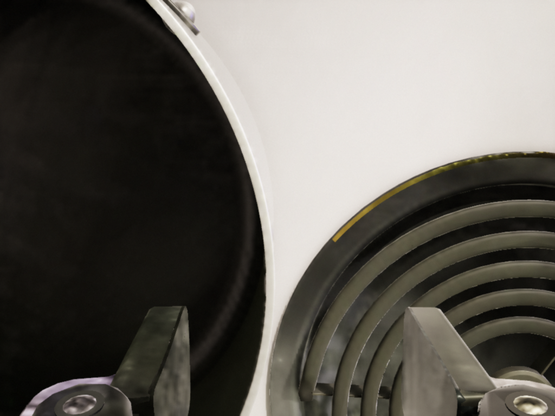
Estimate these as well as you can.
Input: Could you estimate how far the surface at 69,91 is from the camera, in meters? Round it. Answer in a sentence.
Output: I'd say 0.27 metres.
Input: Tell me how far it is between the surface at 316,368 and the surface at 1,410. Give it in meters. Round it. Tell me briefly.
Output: Looks like 0.15 metres.
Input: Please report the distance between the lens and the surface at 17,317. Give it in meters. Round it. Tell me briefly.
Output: Roughly 0.29 metres.
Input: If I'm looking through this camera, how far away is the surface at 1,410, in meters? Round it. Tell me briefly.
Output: Roughly 0.30 metres from the viewpoint.
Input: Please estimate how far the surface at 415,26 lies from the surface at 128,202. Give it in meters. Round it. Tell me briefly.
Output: Somewhere around 0.15 metres.
